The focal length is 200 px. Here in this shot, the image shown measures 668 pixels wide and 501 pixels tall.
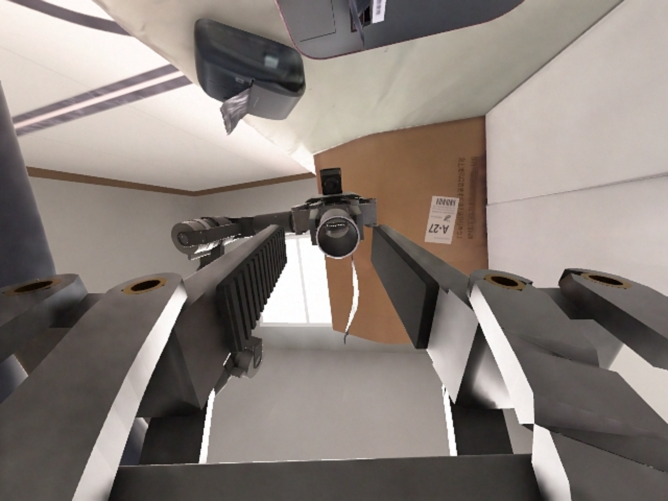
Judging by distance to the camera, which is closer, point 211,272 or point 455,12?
point 211,272

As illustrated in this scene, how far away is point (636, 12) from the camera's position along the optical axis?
9.25 inches

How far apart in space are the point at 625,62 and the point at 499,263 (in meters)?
0.379

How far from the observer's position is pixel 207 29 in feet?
0.695

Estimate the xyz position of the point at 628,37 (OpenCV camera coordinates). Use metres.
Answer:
(0.356, -0.258, 0.243)

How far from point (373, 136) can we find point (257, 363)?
2.426 ft

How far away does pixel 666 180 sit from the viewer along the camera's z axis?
0.236 m

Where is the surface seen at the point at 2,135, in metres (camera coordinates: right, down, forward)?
(-0.367, -0.128, 0.223)

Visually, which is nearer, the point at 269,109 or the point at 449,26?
the point at 449,26

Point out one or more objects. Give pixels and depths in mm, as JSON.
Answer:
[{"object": "black hollow cylinder", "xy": [342, 246], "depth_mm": 148}, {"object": "dark paper strip", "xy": [359, 8], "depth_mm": 121}, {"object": "grey portable printer", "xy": [248, 73], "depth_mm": 239}]

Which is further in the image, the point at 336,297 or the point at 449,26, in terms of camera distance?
the point at 336,297

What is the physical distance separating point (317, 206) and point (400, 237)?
152 mm

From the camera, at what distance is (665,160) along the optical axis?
0.233 meters

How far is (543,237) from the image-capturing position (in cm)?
39.0

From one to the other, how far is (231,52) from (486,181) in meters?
0.605

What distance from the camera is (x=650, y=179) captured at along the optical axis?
0.248 meters

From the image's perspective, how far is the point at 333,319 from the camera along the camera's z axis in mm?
738

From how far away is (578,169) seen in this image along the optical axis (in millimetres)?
318
